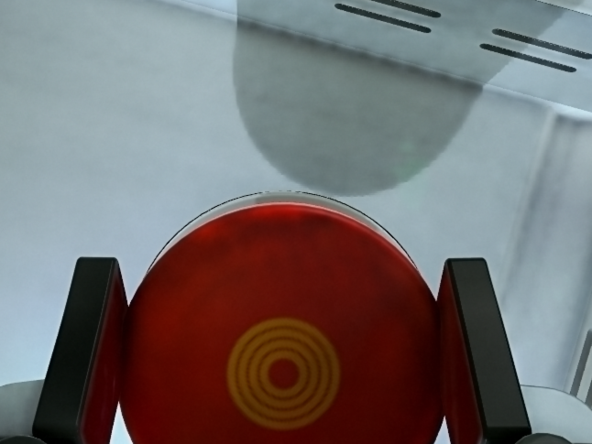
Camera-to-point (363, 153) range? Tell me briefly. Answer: 261 mm or so.
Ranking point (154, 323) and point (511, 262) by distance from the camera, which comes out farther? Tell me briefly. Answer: Point (511, 262), by depth.
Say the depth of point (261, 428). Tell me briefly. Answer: I'd say 142 mm.
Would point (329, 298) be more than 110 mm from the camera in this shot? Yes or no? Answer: yes
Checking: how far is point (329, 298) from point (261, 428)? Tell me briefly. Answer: Best guess: 28 mm.
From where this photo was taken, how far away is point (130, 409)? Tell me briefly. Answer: I'd say 141 mm.
